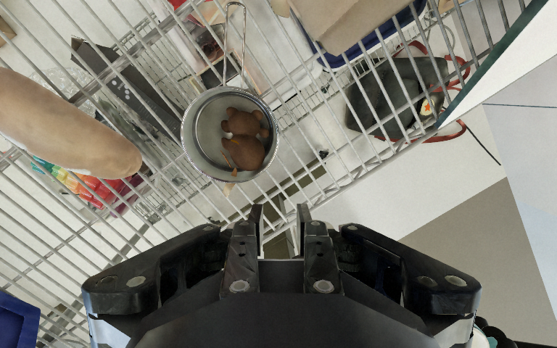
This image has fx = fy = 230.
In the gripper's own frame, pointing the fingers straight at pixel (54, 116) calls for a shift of 185 millimetres to the left and 74 millimetres up.
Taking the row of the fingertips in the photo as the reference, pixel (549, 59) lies above it.
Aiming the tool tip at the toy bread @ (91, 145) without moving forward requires 163 millimetres to the left and 50 millimetres up.
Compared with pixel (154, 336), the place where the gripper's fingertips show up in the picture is higher.
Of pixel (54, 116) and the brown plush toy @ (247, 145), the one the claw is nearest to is the brown plush toy @ (247, 145).
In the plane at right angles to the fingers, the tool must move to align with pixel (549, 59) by 298 millimetres to the right and 140 millimetres up.
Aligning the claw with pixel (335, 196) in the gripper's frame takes 70 millimetres to the right and 19 millimetres down.
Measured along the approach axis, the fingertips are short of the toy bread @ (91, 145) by 39 millimetres.
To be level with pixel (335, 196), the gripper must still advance 118 millimetres.
